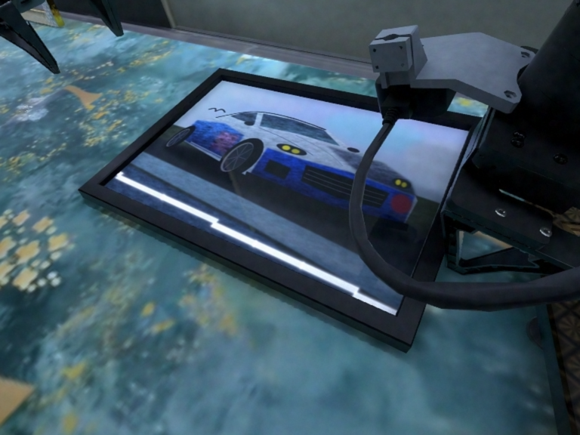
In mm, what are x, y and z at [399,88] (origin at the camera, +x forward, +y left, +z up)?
(200, -65, 76)

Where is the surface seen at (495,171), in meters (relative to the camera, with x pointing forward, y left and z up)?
(0.162, -0.099, 0.022)

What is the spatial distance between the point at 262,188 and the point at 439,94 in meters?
0.160

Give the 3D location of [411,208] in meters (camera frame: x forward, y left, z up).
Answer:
(0.265, -0.096, 0.007)

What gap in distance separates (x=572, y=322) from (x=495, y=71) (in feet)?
0.463

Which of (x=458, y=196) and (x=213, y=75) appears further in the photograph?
(x=213, y=75)

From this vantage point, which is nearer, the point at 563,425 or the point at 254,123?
the point at 563,425

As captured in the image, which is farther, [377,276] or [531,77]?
[531,77]

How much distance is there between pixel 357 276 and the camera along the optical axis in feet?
0.772

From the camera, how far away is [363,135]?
324 millimetres

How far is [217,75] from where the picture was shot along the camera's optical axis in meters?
0.418

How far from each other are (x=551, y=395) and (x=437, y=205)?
0.136 metres

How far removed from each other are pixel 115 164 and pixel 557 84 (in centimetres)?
34.7

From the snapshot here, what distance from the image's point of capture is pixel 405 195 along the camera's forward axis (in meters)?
0.273

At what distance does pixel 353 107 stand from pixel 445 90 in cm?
17.0

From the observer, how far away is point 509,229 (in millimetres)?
156

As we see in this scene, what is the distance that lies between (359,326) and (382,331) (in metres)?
0.015

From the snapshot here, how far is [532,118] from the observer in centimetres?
16.3

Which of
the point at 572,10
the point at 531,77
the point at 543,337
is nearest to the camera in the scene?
the point at 572,10

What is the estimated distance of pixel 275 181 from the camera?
302 mm

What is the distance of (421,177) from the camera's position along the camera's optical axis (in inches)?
11.11

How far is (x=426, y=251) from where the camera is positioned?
0.232m

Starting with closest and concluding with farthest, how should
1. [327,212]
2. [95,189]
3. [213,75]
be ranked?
[327,212] → [95,189] → [213,75]
